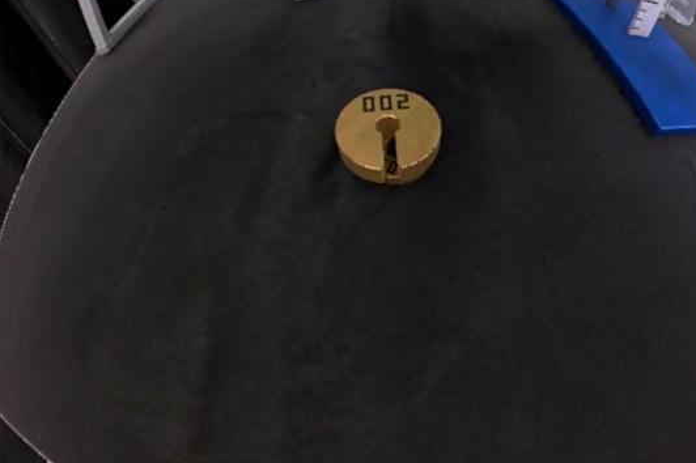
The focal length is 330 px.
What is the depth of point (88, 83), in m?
0.26
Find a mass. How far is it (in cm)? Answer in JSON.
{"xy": [353, 134], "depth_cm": 15.5}
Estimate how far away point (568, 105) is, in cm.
18.2
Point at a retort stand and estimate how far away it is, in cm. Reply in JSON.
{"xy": [615, 35], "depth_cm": 20.1}
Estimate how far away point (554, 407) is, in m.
0.10
